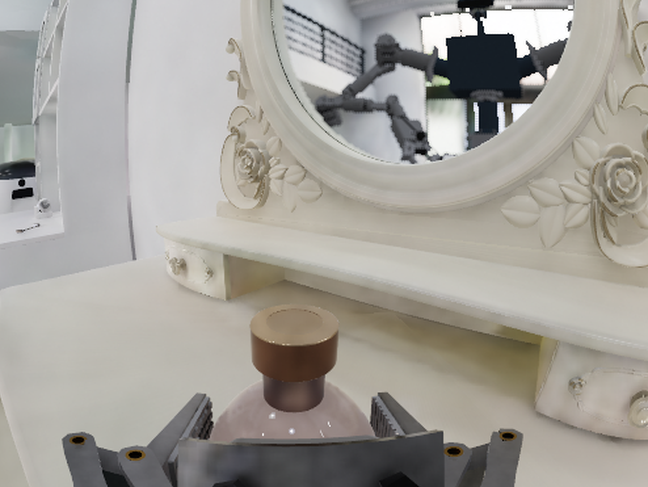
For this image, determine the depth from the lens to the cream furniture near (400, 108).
36.3 centimeters.

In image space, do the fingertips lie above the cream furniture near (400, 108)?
No.

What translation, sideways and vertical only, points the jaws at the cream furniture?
13.6 centimeters to the right; 25.1 centimeters up.

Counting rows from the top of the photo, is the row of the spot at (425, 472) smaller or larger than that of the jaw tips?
Larger.

